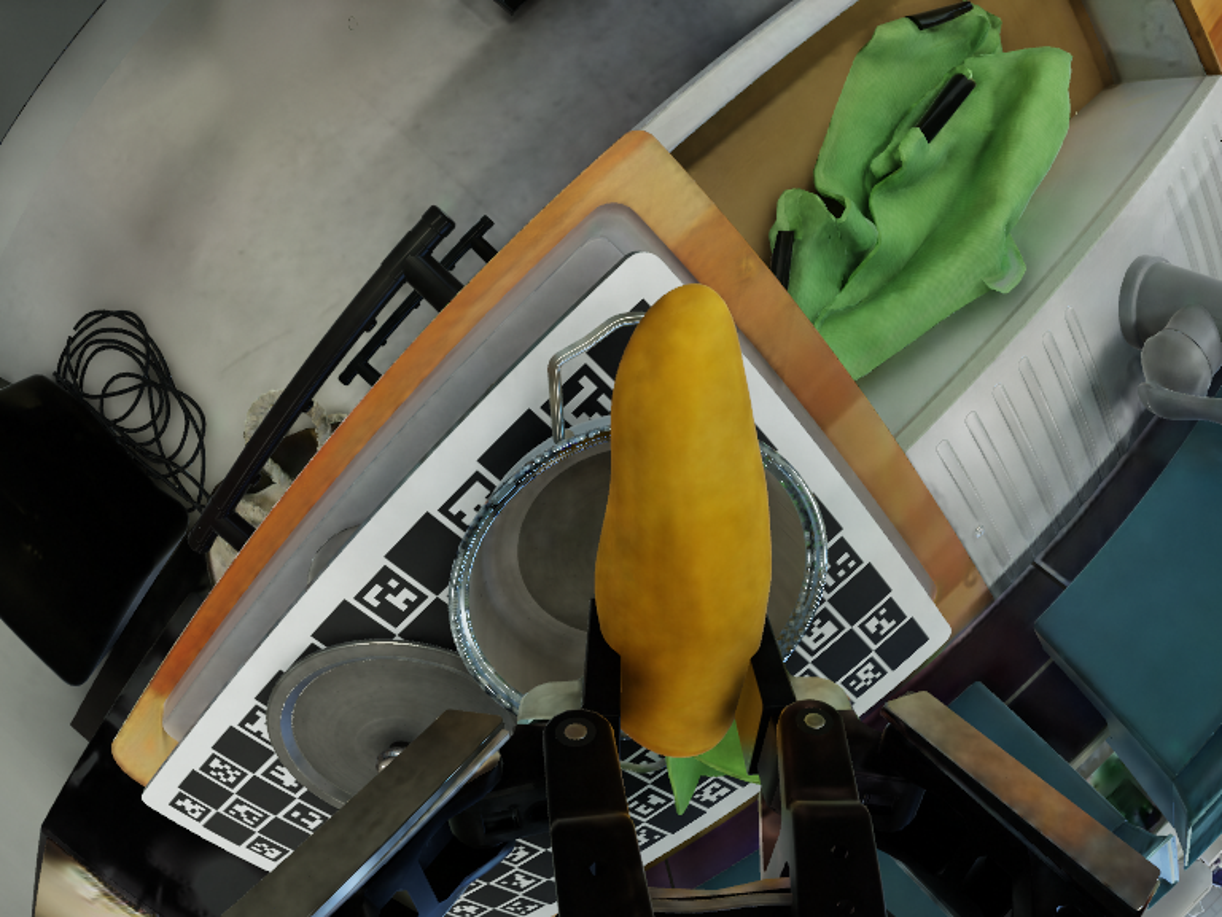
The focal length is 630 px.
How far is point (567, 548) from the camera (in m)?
0.176
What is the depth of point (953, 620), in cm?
27.6
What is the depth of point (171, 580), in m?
0.794
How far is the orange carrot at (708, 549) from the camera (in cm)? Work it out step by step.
Actual size ~ 3.2 cm
Edges: (598, 549), (771, 549)
Size in pixels = 771 - 598 = 173 px
Distance = focal length * actual size / size in pixels = 630 * 3.2 / 173 = 11.7 cm
